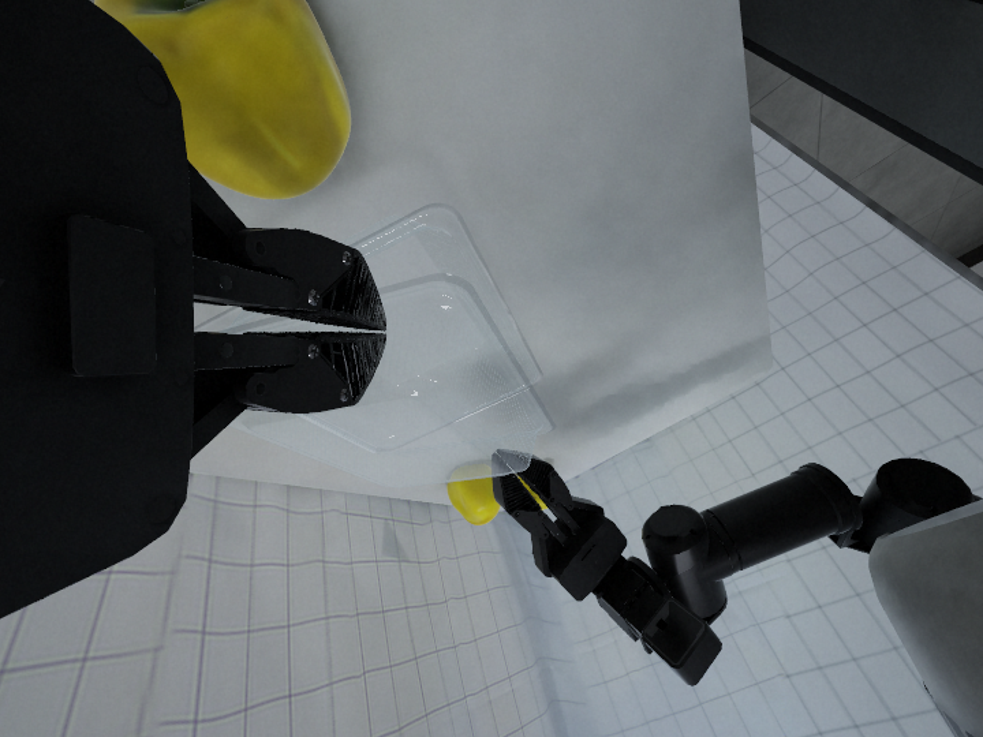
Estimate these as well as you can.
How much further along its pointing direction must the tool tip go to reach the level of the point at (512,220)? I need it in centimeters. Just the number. 12
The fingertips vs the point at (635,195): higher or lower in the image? lower
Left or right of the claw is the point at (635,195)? right
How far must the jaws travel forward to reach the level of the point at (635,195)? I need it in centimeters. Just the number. 15
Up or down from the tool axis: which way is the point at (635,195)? up
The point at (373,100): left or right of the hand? left
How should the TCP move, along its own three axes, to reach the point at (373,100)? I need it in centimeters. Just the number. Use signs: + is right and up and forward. (-1, +12, +2)
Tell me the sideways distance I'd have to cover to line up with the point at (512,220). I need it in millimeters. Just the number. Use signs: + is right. +52
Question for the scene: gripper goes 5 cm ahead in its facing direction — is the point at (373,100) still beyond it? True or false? false
